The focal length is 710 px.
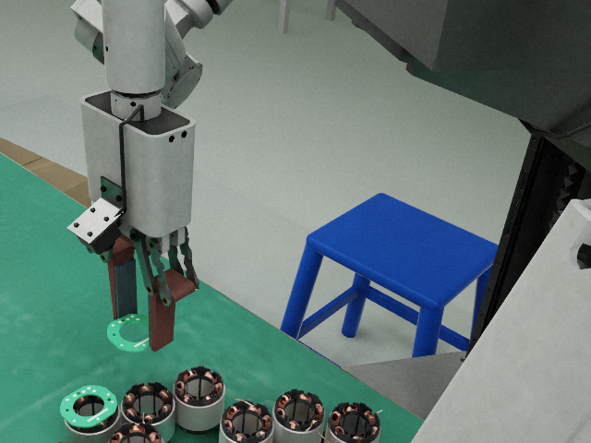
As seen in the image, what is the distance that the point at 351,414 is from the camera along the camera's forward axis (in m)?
0.604

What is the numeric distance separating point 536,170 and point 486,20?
0.364 m

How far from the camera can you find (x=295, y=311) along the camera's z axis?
4.971ft

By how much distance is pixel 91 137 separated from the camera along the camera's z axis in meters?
0.507

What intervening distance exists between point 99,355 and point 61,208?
0.926 feet

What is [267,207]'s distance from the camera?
7.875 ft

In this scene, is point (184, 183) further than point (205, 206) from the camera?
No

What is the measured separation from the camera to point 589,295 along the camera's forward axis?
8.04 inches

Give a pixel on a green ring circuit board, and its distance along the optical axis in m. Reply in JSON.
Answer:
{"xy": [117, 342], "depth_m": 0.579}

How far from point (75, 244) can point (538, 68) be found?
56.4cm

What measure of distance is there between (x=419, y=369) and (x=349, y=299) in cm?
54.7

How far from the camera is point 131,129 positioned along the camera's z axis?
47.0 cm

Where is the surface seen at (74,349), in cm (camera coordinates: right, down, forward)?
(-21.4, 12.4, 68.4)

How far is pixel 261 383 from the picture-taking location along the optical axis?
671mm

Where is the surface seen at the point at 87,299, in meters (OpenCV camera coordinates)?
(-0.220, 0.083, 0.749)

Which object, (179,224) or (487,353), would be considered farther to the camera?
(179,224)

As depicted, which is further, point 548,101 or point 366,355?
point 366,355

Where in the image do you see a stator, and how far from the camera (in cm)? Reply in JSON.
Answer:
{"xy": [208, 388], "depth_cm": 62.3}

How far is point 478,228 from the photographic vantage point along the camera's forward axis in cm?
241.9
